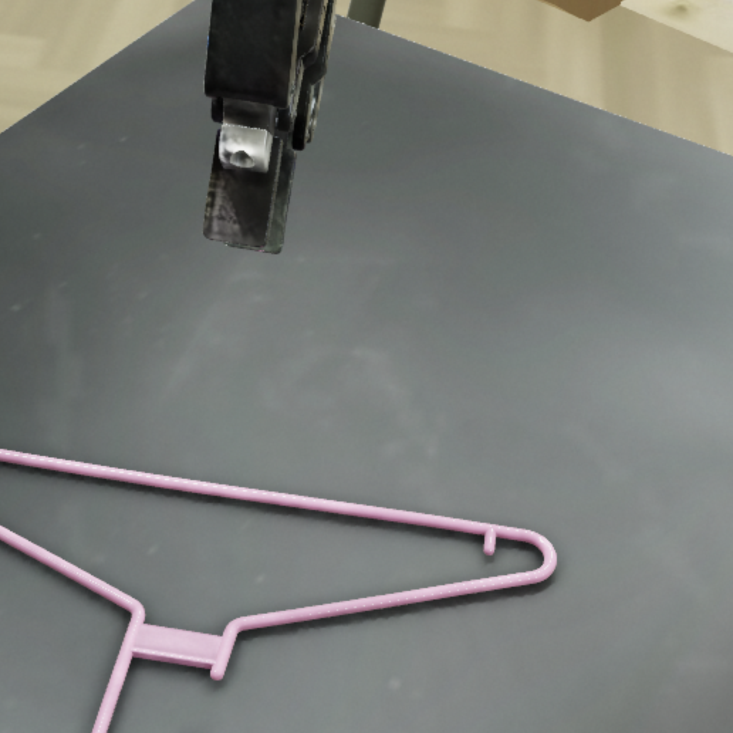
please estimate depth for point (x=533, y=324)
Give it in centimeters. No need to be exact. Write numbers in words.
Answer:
Ninety-eight centimetres
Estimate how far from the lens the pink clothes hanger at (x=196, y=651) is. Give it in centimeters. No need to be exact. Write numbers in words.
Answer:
Seventy-six centimetres
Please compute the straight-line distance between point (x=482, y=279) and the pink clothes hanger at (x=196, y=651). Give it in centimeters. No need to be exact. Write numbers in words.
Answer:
Thirty-seven centimetres
